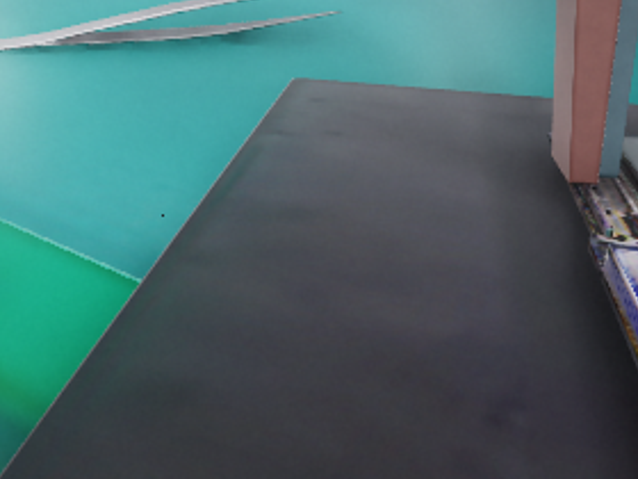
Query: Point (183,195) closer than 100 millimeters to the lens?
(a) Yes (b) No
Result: b
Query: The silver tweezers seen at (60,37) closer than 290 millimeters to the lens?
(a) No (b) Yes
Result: b
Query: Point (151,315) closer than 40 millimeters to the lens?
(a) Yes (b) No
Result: b
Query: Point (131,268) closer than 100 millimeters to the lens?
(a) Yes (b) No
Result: b
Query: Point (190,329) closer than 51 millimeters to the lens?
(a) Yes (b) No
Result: b
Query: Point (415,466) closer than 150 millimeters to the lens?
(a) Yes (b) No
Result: a
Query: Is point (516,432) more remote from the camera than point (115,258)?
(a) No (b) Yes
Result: a
